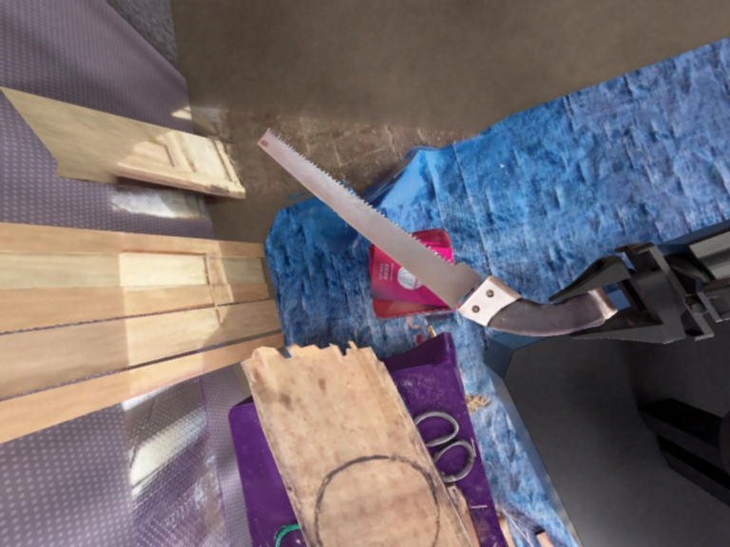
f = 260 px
depth at the grey rings located at <441, 451> (metres)	0.443
depth reading for the hand saw located at <417, 265> (metres)	0.365
the red plastic stool located at <387, 310> depth from viewpoint (metres)	0.751
the spot at <379, 273> camera range (metres)	0.755
